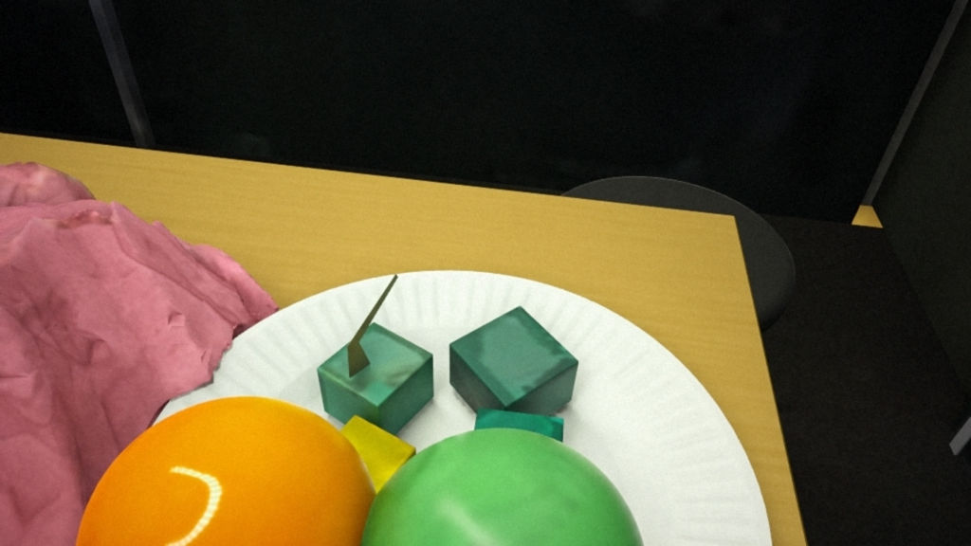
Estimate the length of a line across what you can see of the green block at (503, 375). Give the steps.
Real span ≈ 4.8 cm
Edges: (462, 398), (562, 345)
Span in pixels = √((562 - 462)² + (398 - 345)²) = 113 px
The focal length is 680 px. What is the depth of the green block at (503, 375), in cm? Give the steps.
Distance = focal length · real span / span in pixels = 680 · 4.8 / 113 = 28.9 cm
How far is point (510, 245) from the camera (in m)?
0.38
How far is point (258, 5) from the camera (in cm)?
202.2
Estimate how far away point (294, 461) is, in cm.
17.2
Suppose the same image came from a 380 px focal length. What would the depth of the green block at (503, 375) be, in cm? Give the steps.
Distance = focal length · real span / span in pixels = 380 · 4.8 / 113 = 16.1 cm
